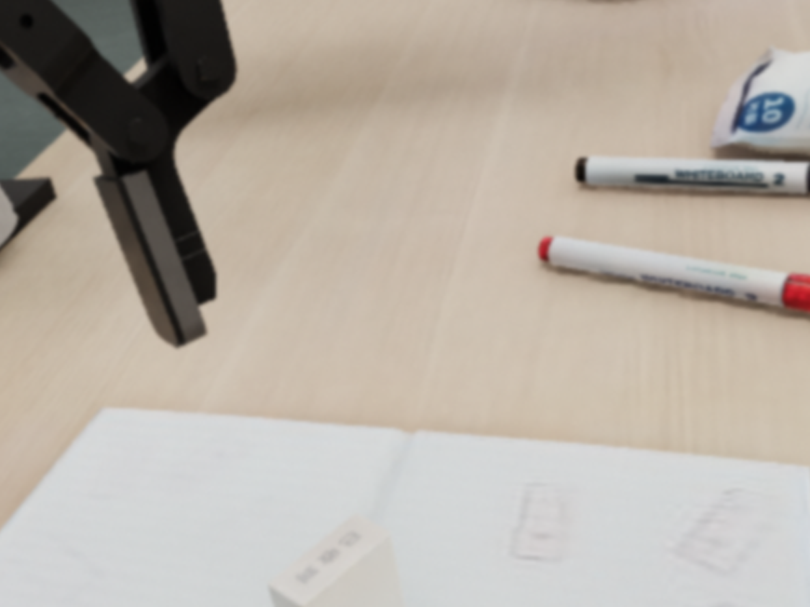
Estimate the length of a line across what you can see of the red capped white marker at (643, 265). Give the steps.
True size ≈ 11.1 cm
Edges: (538, 248), (781, 289)
Size in the image = √((781 - 538)² + (289 - 248)²) = 246 px
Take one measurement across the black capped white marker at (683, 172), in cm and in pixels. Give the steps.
True size ≈ 11.2 cm
Edges: (574, 168), (805, 178)
Size in the image = √((805 - 574)² + (178 - 168)²) = 231 px
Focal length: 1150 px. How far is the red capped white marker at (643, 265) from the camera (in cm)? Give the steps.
Distance = focal length × true size / size in the image = 1150 × 11.1 / 246 = 51.9 cm
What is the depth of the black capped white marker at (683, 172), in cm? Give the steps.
Distance = focal length × true size / size in the image = 1150 × 11.2 / 231 = 55.8 cm
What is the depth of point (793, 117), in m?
0.587
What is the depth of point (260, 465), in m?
0.456
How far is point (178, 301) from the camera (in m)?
0.234
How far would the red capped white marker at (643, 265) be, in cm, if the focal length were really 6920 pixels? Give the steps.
Distance = focal length × true size / size in the image = 6920 × 11.1 / 246 = 312.2 cm
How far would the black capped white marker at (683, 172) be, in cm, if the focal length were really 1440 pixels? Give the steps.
Distance = focal length × true size / size in the image = 1440 × 11.2 / 231 = 69.8 cm
